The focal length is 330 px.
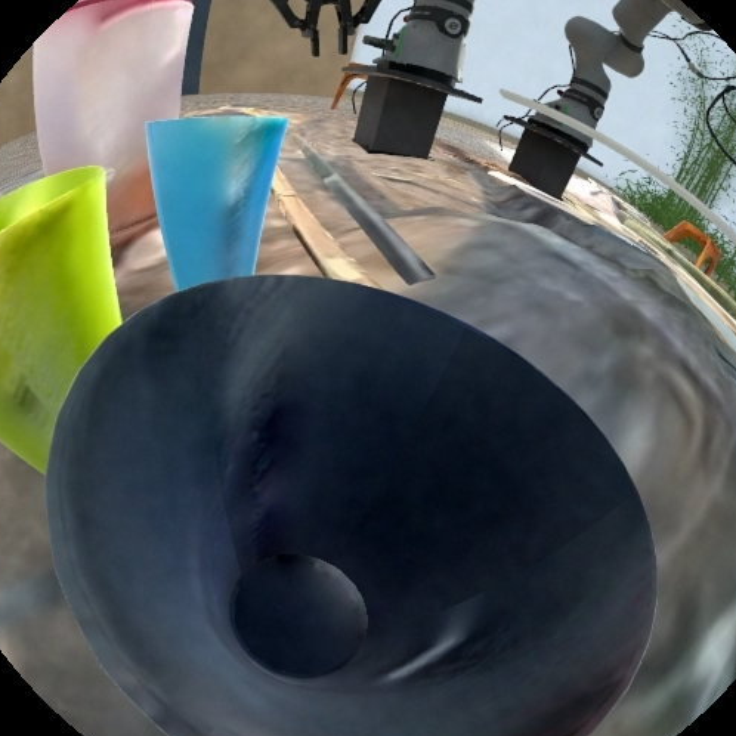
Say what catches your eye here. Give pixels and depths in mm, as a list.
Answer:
- black cup (346, 547): 96 mm
- blue cup (204, 175): 113 mm
- pale strip (730, 340): 193 mm
- orange stool (685, 225): 1124 mm

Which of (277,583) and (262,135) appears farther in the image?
(262,135)

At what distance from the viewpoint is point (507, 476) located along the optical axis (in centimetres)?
6.0

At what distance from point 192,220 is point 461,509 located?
157 mm

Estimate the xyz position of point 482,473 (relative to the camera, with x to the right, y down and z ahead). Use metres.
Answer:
(0.025, 0.023, 0.065)

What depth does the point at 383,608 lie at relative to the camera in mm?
83

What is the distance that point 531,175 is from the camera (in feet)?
2.413

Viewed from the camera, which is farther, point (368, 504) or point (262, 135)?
point (262, 135)

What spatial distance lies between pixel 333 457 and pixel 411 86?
2.274 feet

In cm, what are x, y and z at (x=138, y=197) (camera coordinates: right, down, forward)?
(-19.2, -14.0, 19.8)

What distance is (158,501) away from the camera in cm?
3.9

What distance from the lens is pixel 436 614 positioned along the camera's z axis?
6.0 cm

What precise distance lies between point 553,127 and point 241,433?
1007mm

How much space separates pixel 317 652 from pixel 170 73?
35.2cm

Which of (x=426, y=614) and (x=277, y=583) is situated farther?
(x=277, y=583)

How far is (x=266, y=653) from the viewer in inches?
2.73

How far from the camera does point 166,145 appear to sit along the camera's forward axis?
99 mm

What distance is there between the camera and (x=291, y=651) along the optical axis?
0.238 feet
